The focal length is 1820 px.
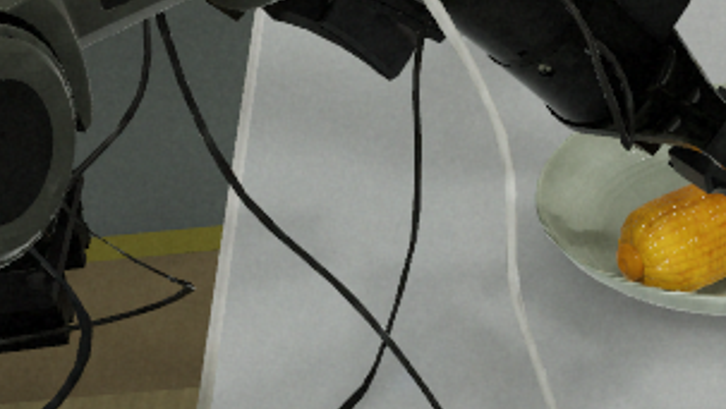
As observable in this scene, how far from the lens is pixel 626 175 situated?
0.902 m

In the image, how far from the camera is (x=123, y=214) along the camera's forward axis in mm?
2485

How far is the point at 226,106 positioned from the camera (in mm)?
2719

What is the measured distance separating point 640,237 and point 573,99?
3.57 inches

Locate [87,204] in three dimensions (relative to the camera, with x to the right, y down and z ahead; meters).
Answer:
(-0.380, 0.000, 2.522)

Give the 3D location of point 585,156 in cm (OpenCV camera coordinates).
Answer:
(11.0, -2.4, 90.1)

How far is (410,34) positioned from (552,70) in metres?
0.167

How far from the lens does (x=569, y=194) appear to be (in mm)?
879

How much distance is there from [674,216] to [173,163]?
6.059 ft

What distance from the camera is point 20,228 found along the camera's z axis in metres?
0.462

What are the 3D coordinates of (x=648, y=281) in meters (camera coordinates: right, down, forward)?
(0.124, 0.033, 0.791)

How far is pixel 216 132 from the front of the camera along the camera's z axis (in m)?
2.651

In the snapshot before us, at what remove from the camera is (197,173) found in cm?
255.4

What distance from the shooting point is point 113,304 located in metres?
2.290

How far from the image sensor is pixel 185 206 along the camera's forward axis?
8.127 feet
